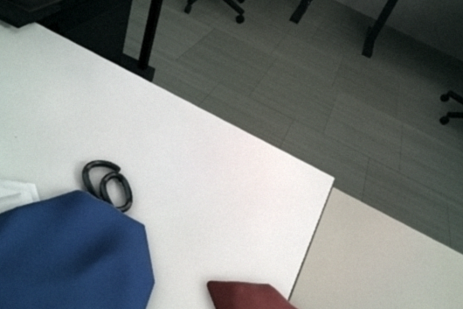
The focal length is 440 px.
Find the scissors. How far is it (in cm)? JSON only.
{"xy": [100, 164], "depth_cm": 57.9}
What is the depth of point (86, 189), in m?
0.55
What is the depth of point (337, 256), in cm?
61.6
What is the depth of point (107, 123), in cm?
65.3
